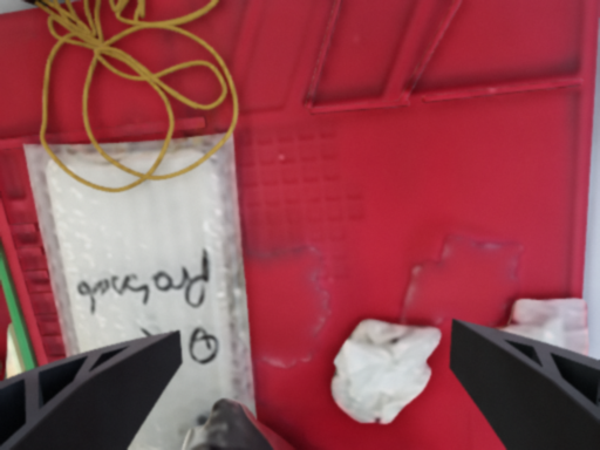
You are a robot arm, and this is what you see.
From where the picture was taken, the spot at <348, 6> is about 5.9 inches away.
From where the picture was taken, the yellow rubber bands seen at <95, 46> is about 6.5 inches away.
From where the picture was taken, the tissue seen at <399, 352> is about 6.8 inches away.
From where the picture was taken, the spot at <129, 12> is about 6.4 inches away.
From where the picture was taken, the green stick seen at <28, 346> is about 8.2 inches away.
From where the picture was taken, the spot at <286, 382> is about 7.7 inches away.
